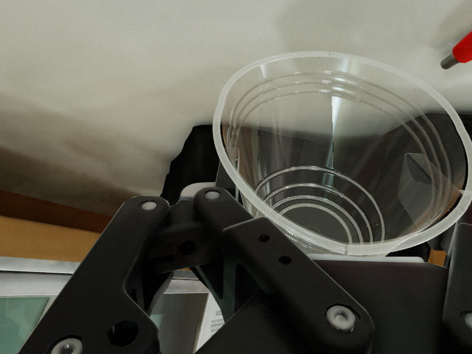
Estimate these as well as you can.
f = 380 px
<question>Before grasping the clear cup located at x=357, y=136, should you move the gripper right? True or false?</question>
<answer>true</answer>
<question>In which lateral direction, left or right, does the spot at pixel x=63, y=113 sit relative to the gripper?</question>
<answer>left</answer>
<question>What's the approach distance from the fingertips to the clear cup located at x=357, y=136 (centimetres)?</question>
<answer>1.3 centimetres</answer>
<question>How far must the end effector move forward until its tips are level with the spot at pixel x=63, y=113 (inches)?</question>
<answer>4.3 inches</answer>
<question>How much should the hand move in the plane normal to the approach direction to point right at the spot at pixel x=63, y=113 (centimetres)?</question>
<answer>16.9 centimetres to the left, then 1.4 centimetres down</answer>
